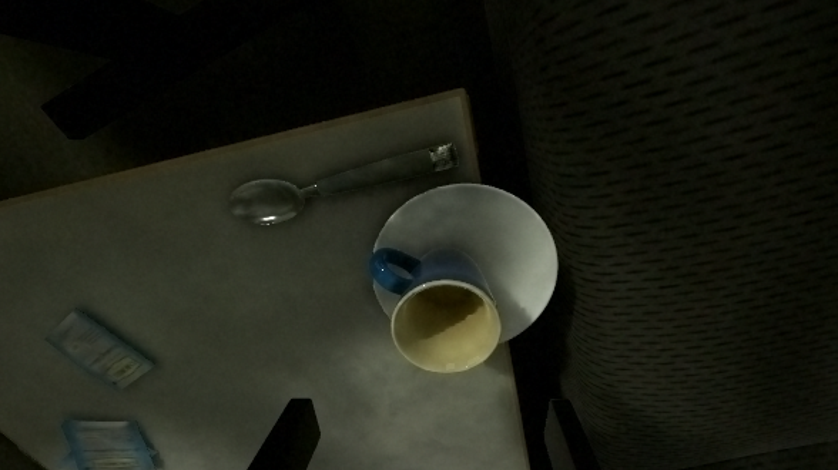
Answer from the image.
<question>Want to know: the cup at pixel [469, 328] or the packet at pixel [100, 356], nearer the gripper tips? Reply in plain English.</question>
<answer>Between the cup at pixel [469, 328] and the packet at pixel [100, 356], the closer to the fingers is the cup.</answer>
<question>Sideways distance, fingertips to pixel [661, 265]? Reply in plain English.</question>
<answer>The left/right displacement of pixel [661, 265] relative to the tool tip is 181 millimetres right.</answer>
<question>Horizontal and vertical move so the jaws point at the tea sachet at pixel [130, 453]? Reply in plain English.</question>
<answer>Centering the claw on the tea sachet at pixel [130, 453] means moving it 346 millimetres left and 224 millimetres down.</answer>
<question>How far left/right must the TCP travel to sit in line with the grey spoon at pixel [267, 208]? Reply in plain English.</question>
<answer>I need to move sideways to line up with the grey spoon at pixel [267, 208], and the move is 129 millimetres left.</answer>
<question>To grab pixel [197, 285], do I steer left or right? Reply in plain English.</question>
<answer>Relative to the gripper, pixel [197, 285] is on the left.</answer>
<question>Would lining up on pixel [485, 325] mean heading right? (Y/N)</question>
<answer>Y</answer>
